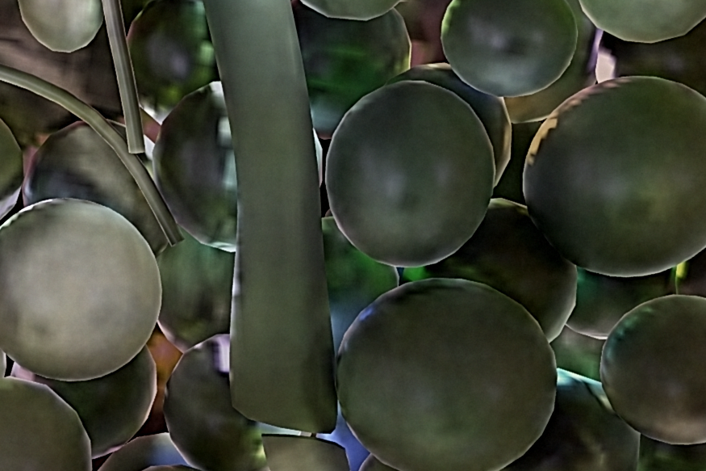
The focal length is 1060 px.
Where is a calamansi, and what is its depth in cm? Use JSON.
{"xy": [625, 170], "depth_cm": 11.2}
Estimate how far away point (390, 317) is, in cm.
11.1
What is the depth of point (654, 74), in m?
0.13
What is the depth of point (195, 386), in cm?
12.8
